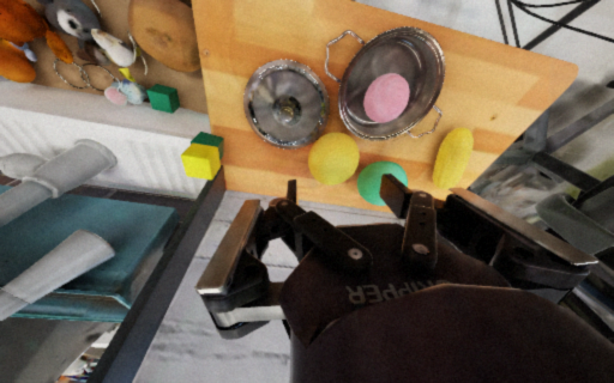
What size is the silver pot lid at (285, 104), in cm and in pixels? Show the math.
True span ≈ 9.9 cm
Edge pixels: (243, 104), (329, 104)
Apparent span = 329 − 243 = 86 px
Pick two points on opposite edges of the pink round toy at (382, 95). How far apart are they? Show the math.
True span ≈ 3.9 cm
Edge pixels: (368, 88), (405, 107)
Apparent span = √((405 − 368)² + (107 − 88)²) = 42 px
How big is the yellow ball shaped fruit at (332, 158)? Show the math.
True span ≈ 6.3 cm
Edge pixels: (314, 177), (353, 138)
Apparent span = √((353 − 314)² + (177 − 138)²) = 55 px
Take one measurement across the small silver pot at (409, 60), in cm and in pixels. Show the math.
True span ≈ 9.9 cm
Edge pixels: (339, 87), (443, 80)
Apparent span = √((443 − 339)² + (87 − 80)²) = 104 px
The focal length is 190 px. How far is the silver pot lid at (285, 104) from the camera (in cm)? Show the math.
Depth = focal length × true span ÷ apparent span = 190 × 9.9 ÷ 86 = 21.9 cm
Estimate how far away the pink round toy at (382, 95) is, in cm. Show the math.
Depth = focal length × true span ÷ apparent span = 190 × 3.9 ÷ 42 = 17.6 cm
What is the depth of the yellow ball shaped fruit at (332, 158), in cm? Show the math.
Depth = focal length × true span ÷ apparent span = 190 × 6.3 ÷ 55 = 21.8 cm
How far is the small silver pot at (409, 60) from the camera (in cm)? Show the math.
Depth = focal length × true span ÷ apparent span = 190 × 9.9 ÷ 104 = 18.1 cm
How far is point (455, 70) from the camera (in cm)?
19.5
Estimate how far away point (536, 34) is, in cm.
61.4
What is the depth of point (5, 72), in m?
0.245
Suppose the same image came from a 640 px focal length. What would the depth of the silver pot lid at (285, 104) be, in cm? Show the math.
Depth = focal length × true span ÷ apparent span = 640 × 9.9 ÷ 86 = 73.7 cm
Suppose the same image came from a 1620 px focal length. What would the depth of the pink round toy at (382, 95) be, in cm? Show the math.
Depth = focal length × true span ÷ apparent span = 1620 × 3.9 ÷ 42 = 150.4 cm
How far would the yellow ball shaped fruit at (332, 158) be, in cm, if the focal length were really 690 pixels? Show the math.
Depth = focal length × true span ÷ apparent span = 690 × 6.3 ÷ 55 = 79.0 cm
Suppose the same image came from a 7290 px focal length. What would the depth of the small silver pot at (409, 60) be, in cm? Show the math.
Depth = focal length × true span ÷ apparent span = 7290 × 9.9 ÷ 104 = 694.0 cm
